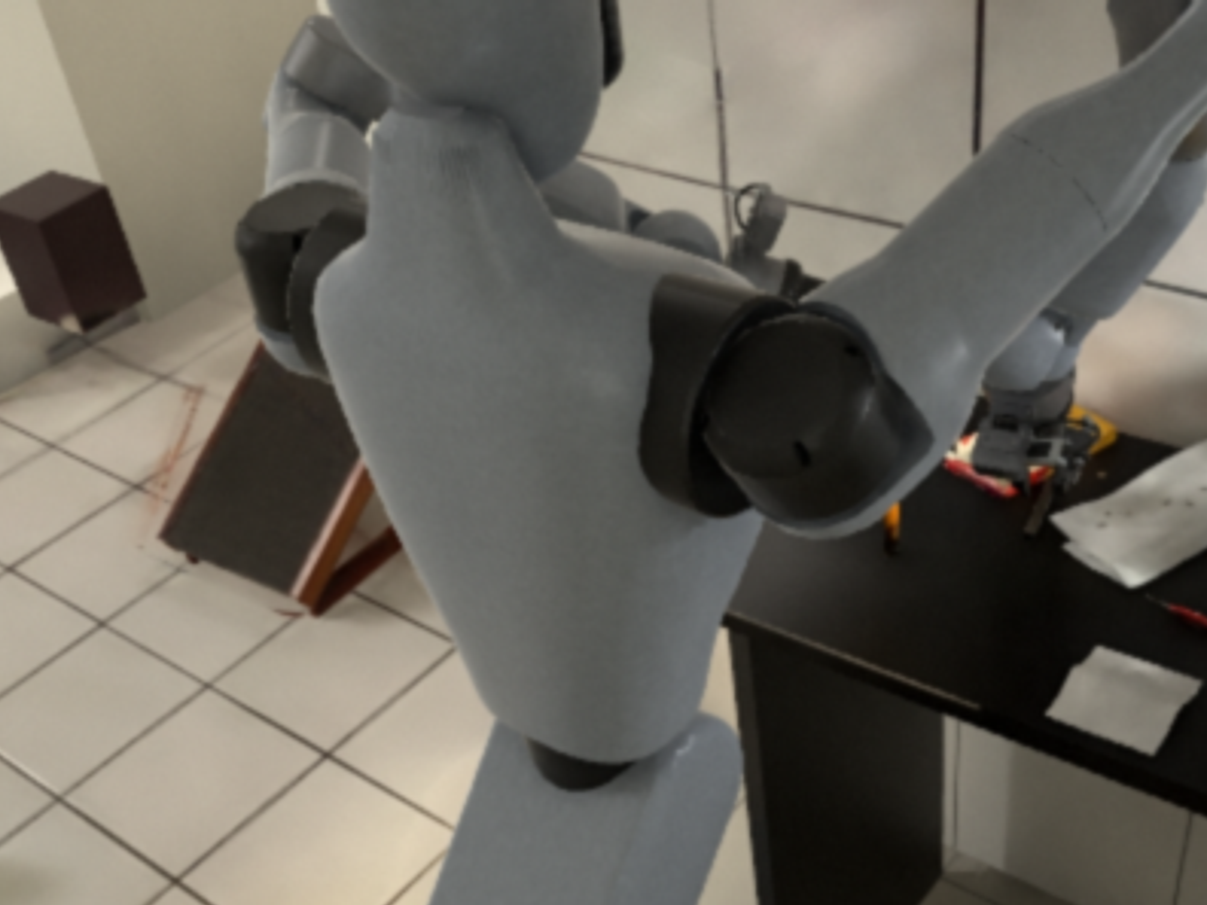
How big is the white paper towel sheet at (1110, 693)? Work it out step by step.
Physical span ≈ 8.7 cm
Opposite edges: (1066, 677), (1172, 716)
Apparent span = √((1172 - 1066)² + (716 - 677)²) = 113 px
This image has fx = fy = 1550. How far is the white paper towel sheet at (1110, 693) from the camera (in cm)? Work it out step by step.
Depth = focal length · physical span / apparent span = 1550 · 8.7 / 113 = 119.3 cm
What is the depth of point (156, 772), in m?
2.498
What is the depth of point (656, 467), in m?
0.889
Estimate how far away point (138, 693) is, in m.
2.655
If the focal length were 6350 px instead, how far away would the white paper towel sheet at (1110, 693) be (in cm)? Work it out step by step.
Depth = focal length · physical span / apparent span = 6350 · 8.7 / 113 = 488.9 cm
